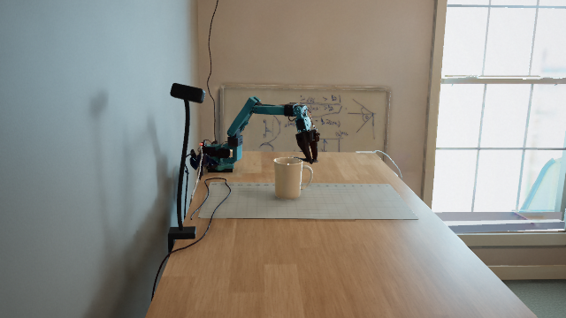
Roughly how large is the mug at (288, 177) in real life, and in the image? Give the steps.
Physical size: about 10.4 cm
Endpoints: (274, 178), (312, 177)
Apparent size = sqrt((312 - 274)^2 + (178 - 177)^2) = 38 px
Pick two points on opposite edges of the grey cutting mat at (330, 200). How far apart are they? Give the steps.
Physical size: about 52.6 cm
Endpoints: (207, 200), (404, 201)
Apparent size = sqrt((404 - 207)^2 + (201 - 200)^2) = 197 px
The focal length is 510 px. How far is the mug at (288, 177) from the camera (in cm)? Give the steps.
Distance = focal length * physical size / apparent size = 510 * 10.4 / 38 = 139.6 cm
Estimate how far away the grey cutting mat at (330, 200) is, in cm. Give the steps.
Distance = focal length * physical size / apparent size = 510 * 52.6 / 197 = 136.2 cm
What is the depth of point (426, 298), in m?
0.866
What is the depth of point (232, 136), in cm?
160.4
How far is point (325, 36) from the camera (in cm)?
253.2
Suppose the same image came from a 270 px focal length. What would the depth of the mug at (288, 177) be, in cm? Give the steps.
Distance = focal length * physical size / apparent size = 270 * 10.4 / 38 = 73.9 cm
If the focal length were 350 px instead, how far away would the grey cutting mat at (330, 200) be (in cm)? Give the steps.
Distance = focal length * physical size / apparent size = 350 * 52.6 / 197 = 93.5 cm
